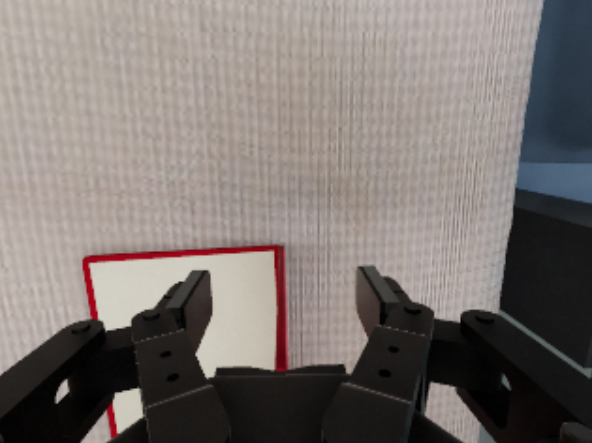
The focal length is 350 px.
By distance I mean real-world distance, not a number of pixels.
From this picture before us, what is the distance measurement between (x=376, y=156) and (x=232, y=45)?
14.2 centimetres

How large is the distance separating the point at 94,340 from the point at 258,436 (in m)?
0.059

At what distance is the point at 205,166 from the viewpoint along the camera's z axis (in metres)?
0.275

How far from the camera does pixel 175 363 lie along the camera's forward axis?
7.7cm

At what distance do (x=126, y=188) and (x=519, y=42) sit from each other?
13.05 inches

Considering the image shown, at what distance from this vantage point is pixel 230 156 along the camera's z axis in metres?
0.275

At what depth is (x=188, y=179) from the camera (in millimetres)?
276

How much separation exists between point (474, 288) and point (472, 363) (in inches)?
10.16

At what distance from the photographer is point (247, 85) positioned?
0.865 ft

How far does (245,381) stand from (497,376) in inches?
2.76

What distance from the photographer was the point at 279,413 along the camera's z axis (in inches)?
2.79

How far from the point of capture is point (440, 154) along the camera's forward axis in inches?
11.68

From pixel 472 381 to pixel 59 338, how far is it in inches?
4.54

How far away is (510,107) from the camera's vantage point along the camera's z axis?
294 millimetres

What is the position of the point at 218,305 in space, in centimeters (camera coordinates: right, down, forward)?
(-6.7, 6.9, 29.8)

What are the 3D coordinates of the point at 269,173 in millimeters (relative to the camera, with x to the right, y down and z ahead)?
(-23, -41, 283)

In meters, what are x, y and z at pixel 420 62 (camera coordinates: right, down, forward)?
(0.096, -0.126, 0.276)

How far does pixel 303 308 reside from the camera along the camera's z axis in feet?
1.037
